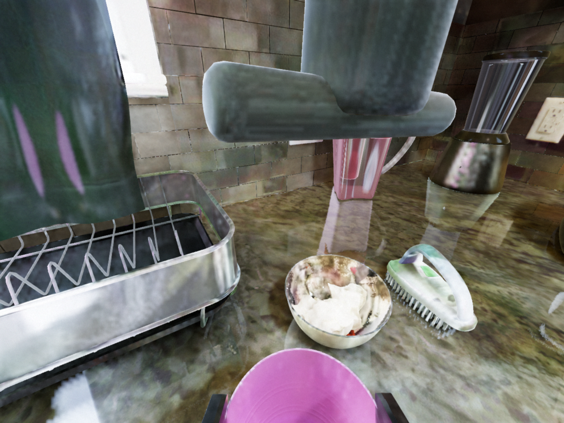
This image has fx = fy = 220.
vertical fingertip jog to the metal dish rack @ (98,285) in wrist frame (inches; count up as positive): 1.6
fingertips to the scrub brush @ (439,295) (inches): 10.4
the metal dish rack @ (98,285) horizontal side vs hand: left
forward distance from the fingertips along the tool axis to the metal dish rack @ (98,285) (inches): 2.4
